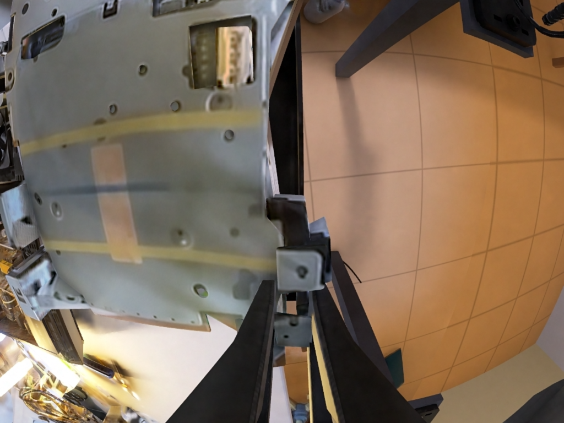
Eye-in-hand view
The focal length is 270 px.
Looking at this photo, what's the depth of the spot at pixel (x=339, y=107)?
A) 78.1 cm B) 36.2 cm C) 53.2 cm

A

38 cm: is the spot at pixel (x=440, y=195) farther than that from the camera?
A) Yes B) No

A

depth of the spot at pixel (x=322, y=278)
A) 7.7 cm B) 14.3 cm C) 2.2 cm D) 4.1 cm

A

Estimate how far from the lens the spot at pixel (x=76, y=406) is.
A) 6.4 cm B) 11.9 cm C) 22.4 cm

C

What's the distance from my viewpoint to the spot at pixel (x=20, y=261)?
A) 15.6 cm B) 30.7 cm C) 7.9 cm D) 60.7 cm

A

What's the range from the camera to the spot at pixel (x=367, y=97)?
A) 77.6 cm B) 46.9 cm

A

What's the depth to the spot at pixel (x=561, y=161)?
A) 61.9 cm B) 43.4 cm C) 125.9 cm D) 88.2 cm

D

